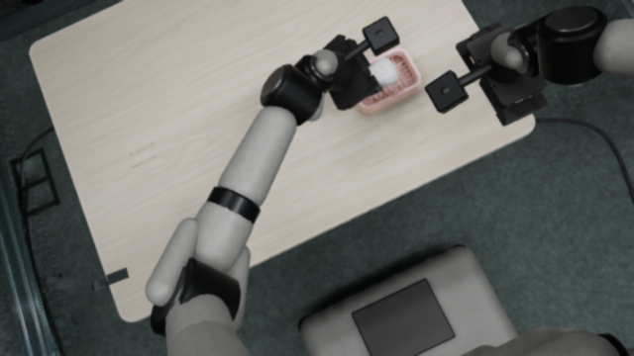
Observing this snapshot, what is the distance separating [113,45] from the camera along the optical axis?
1051 mm

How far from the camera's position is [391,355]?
4.086 feet

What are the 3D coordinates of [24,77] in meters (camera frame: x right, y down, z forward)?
(-0.966, -0.332, 1.767)

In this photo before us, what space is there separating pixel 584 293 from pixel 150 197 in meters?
1.159

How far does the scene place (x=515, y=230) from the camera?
4.910 feet

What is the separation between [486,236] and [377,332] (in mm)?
456

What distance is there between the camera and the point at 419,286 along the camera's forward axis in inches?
50.30

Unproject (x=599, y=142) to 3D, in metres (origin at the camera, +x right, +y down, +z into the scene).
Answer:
(0.810, -0.101, 1.535)

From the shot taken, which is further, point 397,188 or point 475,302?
point 475,302

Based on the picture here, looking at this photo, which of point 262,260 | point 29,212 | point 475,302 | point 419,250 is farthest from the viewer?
point 29,212

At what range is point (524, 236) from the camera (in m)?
1.490

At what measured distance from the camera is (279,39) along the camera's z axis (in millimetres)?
1020

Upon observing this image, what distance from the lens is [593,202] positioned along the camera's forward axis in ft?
4.907

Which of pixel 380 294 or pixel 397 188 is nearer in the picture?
pixel 397 188

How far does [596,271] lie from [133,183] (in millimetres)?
1216

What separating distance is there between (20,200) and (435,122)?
133.5 cm

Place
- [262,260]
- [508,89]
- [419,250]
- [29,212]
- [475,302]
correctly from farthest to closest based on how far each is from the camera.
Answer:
[29,212] → [419,250] → [475,302] → [262,260] → [508,89]

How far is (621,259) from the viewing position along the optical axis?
1452 mm

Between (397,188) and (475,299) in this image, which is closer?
(397,188)

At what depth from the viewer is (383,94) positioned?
97.1 cm

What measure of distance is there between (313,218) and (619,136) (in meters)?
1.078

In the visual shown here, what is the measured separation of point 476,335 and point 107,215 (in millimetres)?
854

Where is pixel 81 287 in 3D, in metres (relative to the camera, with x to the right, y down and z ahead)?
(-0.692, 0.322, 1.575)
